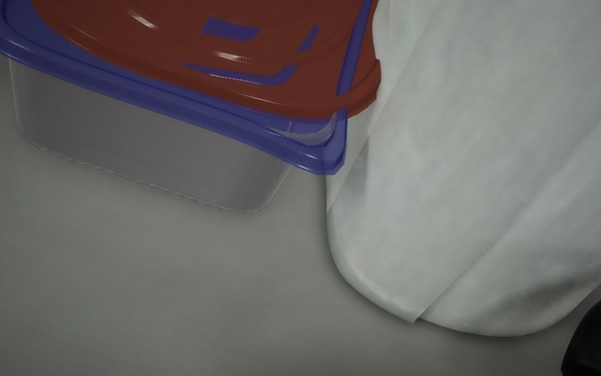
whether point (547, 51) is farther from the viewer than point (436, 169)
nope
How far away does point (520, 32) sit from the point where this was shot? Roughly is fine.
approximately 27 centimeters
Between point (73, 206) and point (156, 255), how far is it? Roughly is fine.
approximately 5 centimeters
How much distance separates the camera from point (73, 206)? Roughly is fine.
approximately 40 centimeters
